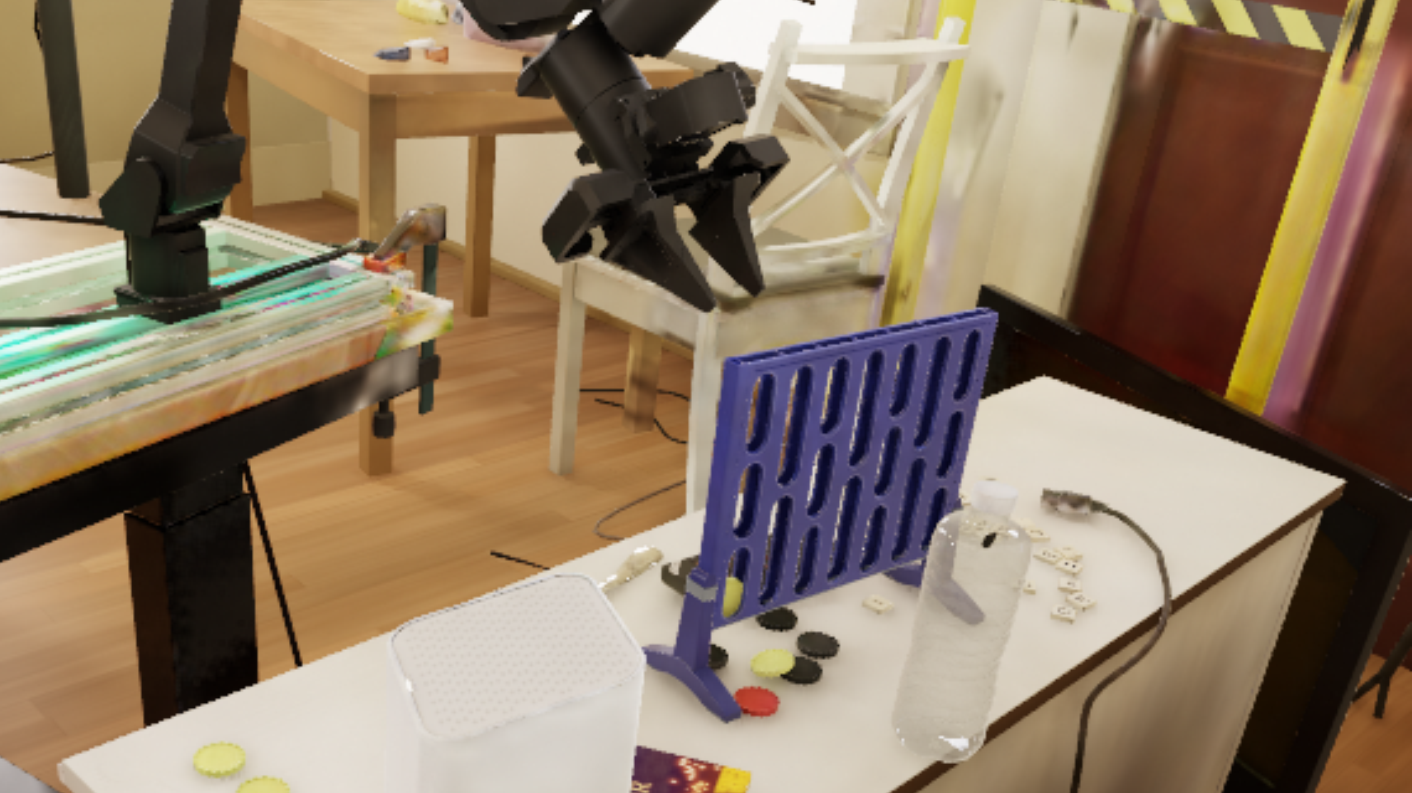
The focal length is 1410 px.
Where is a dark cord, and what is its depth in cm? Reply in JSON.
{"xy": [1083, 504], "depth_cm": 131.3}
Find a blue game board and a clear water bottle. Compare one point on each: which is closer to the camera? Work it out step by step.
Blue game board: pixel (937, 457), depth ≈ 106.5 cm
Clear water bottle: pixel (969, 583), depth ≈ 88.2 cm
Compare the depths: 88.2 < 106.5
Answer: clear water bottle
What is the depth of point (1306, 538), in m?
1.456
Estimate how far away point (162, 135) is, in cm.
108.3
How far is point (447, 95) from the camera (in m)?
2.434
